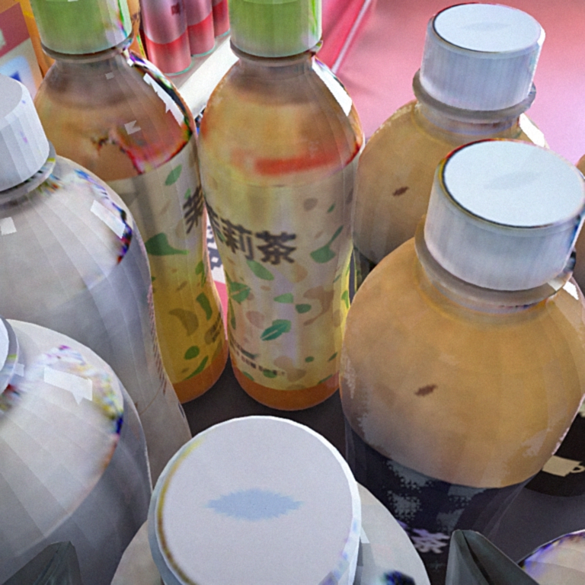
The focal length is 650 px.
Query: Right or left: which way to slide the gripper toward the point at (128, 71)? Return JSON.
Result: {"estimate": "left"}
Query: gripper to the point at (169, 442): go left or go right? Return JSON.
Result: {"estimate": "left"}
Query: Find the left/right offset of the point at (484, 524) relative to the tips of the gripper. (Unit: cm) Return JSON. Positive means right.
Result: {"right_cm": 6.9}
